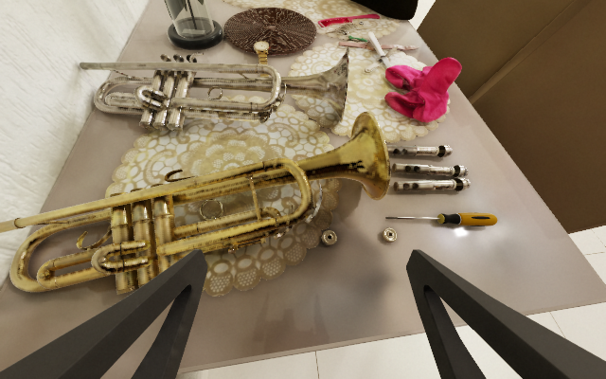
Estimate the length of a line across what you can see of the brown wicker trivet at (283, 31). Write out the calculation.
Actual span ~ 25.0 cm
Edge pixels: (223, 31), (317, 31)
Apparent span = 317 - 223 = 94 px
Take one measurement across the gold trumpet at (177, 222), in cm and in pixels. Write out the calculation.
Actual span ~ 47.4 cm
Edge pixels: (9, 273), (388, 158)
Apparent span = sqrt((388 - 9)**2 + (273 - 158)**2) = 396 px
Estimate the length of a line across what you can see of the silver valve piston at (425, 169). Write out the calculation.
Actual span ~ 12.5 cm
Edge pixels: (392, 169), (468, 171)
Apparent span = sqrt((468 - 392)**2 + (171 - 169)**2) = 76 px
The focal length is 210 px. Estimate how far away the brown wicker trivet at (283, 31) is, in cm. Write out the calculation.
Distance from the camera = focal length * actual span / apparent span = 210 * 25.0 / 94 = 55.9 cm
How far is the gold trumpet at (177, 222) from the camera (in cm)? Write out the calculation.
Distance from the camera = focal length * actual span / apparent span = 210 * 47.4 / 396 = 25.1 cm
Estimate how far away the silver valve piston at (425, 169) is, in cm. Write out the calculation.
Distance from the camera = focal length * actual span / apparent span = 210 * 12.5 / 76 = 34.5 cm
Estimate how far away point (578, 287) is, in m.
0.29
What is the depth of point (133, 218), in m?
0.24
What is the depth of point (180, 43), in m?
0.49
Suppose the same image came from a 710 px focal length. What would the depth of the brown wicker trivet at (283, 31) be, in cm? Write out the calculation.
Distance from the camera = focal length * actual span / apparent span = 710 * 25.0 / 94 = 188.8 cm
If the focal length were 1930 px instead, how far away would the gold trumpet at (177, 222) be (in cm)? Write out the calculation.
Distance from the camera = focal length * actual span / apparent span = 1930 * 47.4 / 396 = 231.0 cm
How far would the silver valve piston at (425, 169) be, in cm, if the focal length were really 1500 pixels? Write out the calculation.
Distance from the camera = focal length * actual span / apparent span = 1500 * 12.5 / 76 = 246.7 cm
